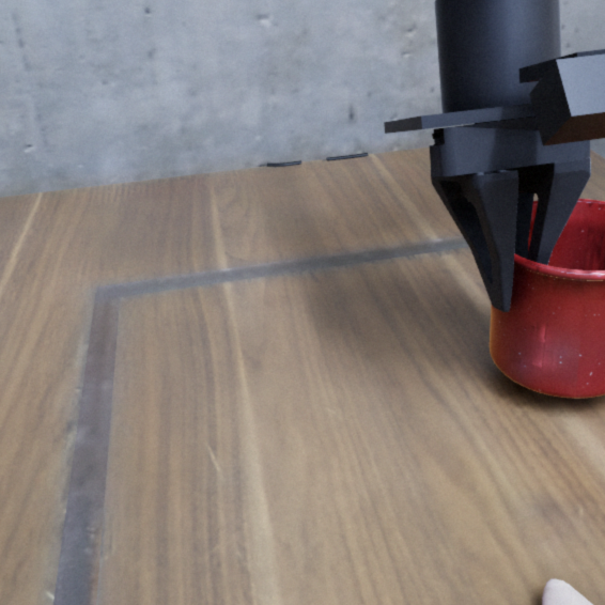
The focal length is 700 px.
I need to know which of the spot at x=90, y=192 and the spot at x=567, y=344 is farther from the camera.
the spot at x=90, y=192
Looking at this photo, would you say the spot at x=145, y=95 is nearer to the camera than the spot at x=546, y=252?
no
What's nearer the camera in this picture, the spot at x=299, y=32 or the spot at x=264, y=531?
the spot at x=264, y=531
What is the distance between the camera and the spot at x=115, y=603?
11.9 inches
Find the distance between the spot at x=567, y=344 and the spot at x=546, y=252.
1.9 inches
